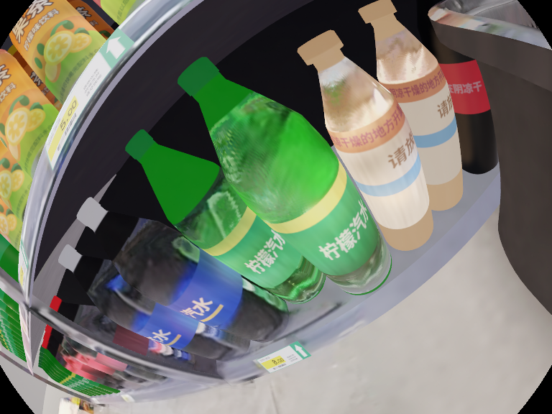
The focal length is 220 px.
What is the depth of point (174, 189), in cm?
20.0
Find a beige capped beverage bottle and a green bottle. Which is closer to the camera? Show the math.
Beige capped beverage bottle: at (405, 220), depth ≈ 23.1 cm
Green bottle: at (314, 221), depth ≈ 17.7 cm
Depths: 17.7 < 23.1
Closer: green bottle
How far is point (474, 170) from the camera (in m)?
0.250
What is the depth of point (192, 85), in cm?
13.3
